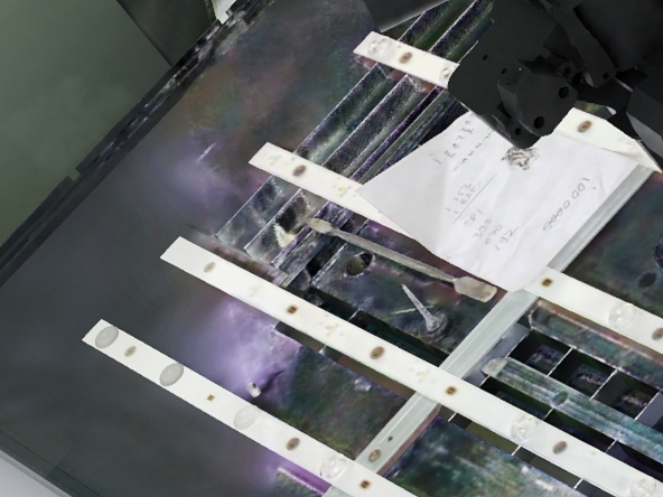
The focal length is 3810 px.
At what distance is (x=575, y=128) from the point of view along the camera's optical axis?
6.651 ft

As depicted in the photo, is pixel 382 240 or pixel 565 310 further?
pixel 382 240

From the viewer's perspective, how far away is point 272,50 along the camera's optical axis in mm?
2229

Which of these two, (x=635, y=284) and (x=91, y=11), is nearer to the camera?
(x=635, y=284)

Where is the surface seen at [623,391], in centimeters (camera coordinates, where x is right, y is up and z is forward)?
(14.4, -7.1, 188.4)

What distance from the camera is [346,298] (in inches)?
80.66

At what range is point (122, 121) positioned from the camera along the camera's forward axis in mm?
2224

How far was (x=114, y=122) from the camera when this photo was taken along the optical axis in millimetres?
3270

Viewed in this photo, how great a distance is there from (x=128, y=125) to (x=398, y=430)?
36.1 centimetres

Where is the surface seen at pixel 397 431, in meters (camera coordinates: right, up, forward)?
(0.033, -0.093, 1.939)

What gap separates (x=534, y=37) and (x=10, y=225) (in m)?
1.505

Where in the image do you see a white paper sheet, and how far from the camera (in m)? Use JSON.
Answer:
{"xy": [534, 212], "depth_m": 1.992}

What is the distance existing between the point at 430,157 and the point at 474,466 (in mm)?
240

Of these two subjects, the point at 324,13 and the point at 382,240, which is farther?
the point at 324,13

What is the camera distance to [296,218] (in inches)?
84.26

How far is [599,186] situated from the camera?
6.483 feet

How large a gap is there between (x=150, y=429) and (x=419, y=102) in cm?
24.9

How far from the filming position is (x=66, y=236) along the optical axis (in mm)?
2202
